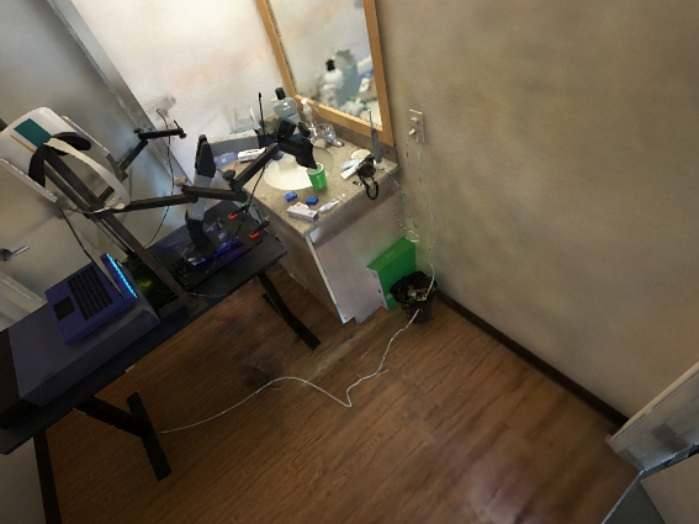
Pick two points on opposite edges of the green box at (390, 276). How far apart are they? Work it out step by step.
Physical span ≈ 28.4 cm
Edges: (376, 289), (415, 256)
Apparent span = √((415 − 376)² + (289 − 256)²) = 51 px
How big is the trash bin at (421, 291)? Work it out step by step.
Physical span ≈ 27.2 cm
Edges: (405, 276), (431, 315)
Apparent span = √((431 − 405)² + (315 − 276)²) = 47 px
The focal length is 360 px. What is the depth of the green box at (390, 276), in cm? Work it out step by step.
Depth = focal length × physical span / apparent span = 360 × 28.4 / 51 = 200.5 cm
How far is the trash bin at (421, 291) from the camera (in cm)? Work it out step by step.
Depth = focal length × physical span / apparent span = 360 × 27.2 / 47 = 208.3 cm
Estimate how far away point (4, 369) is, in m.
1.340
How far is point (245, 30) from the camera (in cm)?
173.0
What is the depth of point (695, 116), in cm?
73.4
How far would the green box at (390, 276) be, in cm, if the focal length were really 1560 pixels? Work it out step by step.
Depth = focal length × physical span / apparent span = 1560 × 28.4 / 51 = 868.7 cm
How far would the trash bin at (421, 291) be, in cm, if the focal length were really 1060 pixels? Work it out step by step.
Depth = focal length × physical span / apparent span = 1060 × 27.2 / 47 = 613.4 cm
